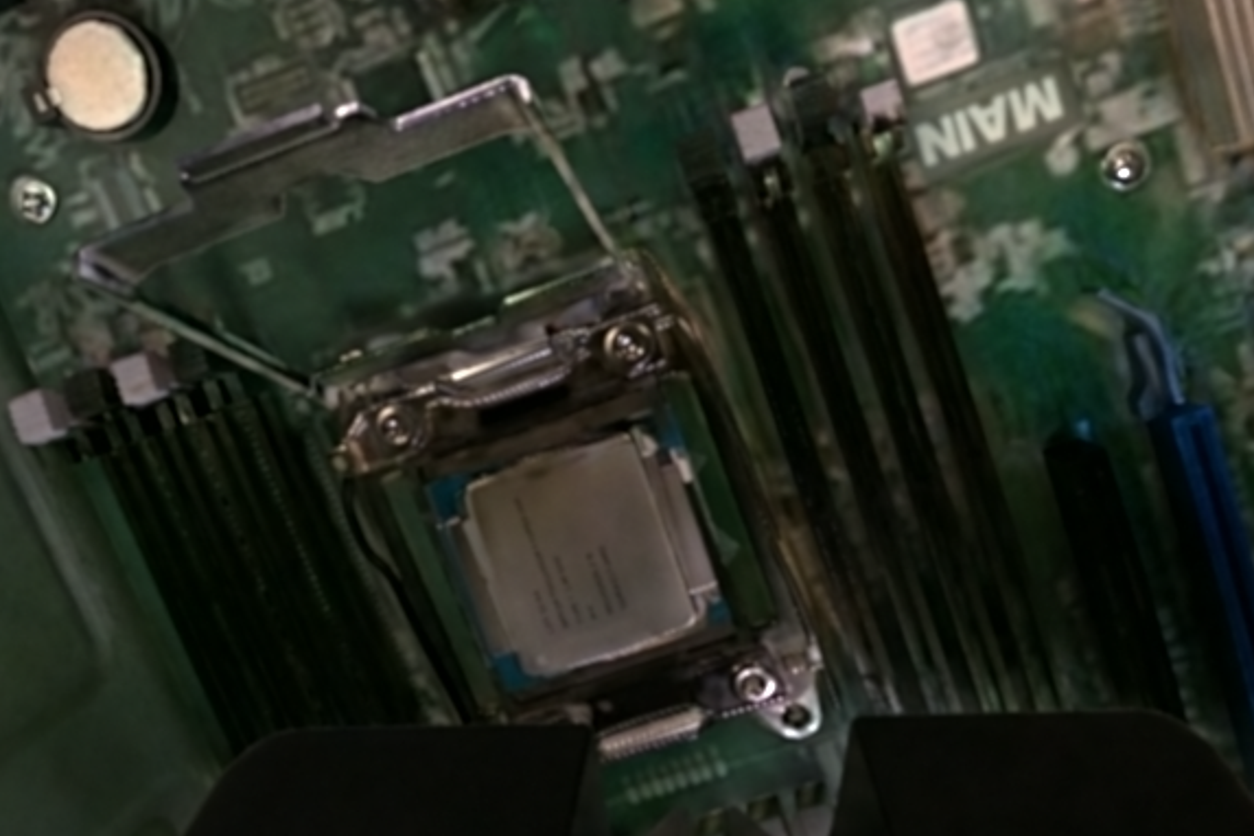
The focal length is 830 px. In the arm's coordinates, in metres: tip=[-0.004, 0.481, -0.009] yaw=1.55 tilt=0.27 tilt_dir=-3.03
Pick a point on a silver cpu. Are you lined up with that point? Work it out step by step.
Silver cpu: pixel (563, 561)
Spot straight below the gripper: (708, 742)
Offset right in the picture ≈ -0.027 m
Offset up in the picture ≈ 0.042 m
Picture right, in the arm's axes = (cos(yaw), sin(yaw)) = (cos(1.55), sin(1.55)) = (0.021, 1.000)
Picture up, in the arm's axes = (-sin(yaw), cos(yaw)) = (-1.000, 0.021)
Move = offset right × picture right + offset up × picture up = -0.027 × (0.021, 1.000) + 0.042 × (-1.000, 0.021) = (-0.043, -0.026) m
New position = tip + move = (-0.004, 0.481) + (-0.043, -0.026) = (-0.047, 0.455) m
Distance to move = √((-0.043)² + (-0.026)²) = 0.050 m
Lined up (within 0.02 m)? 0.050 ≥ 0.02, so no
